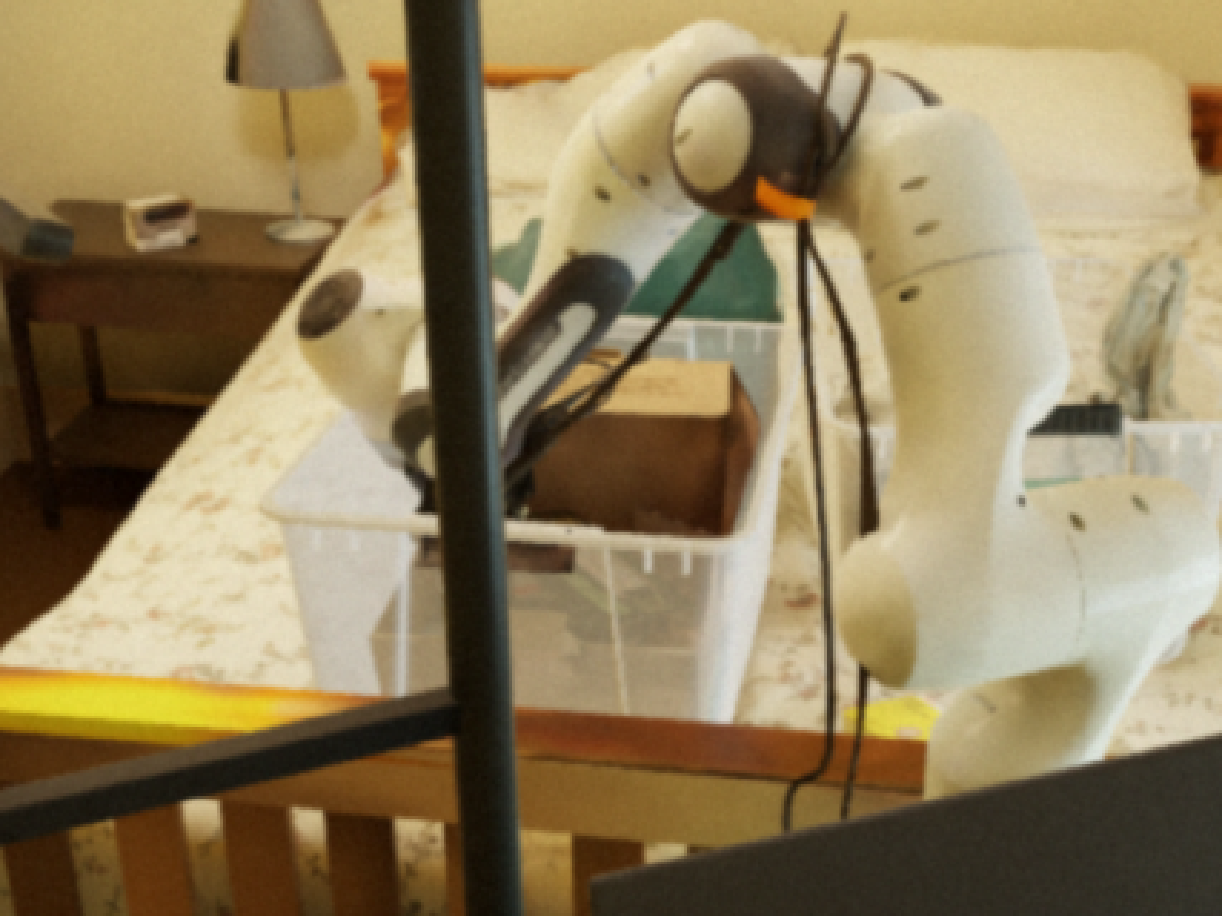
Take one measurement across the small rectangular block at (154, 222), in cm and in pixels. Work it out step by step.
Physical size: about 12.7 cm
Opposite edges: (126, 227), (197, 217)
Apparent size = sqrt((197 - 126)^2 + (227 - 217)^2) = 72 px
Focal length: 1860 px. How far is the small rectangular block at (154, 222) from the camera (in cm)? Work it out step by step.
Depth = focal length * physical size / apparent size = 1860 * 12.7 / 72 = 328.1 cm
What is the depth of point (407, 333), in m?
1.49
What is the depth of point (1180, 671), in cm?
173.5
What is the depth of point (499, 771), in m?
1.01
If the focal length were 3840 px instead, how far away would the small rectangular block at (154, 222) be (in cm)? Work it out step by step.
Depth = focal length * physical size / apparent size = 3840 * 12.7 / 72 = 677.3 cm
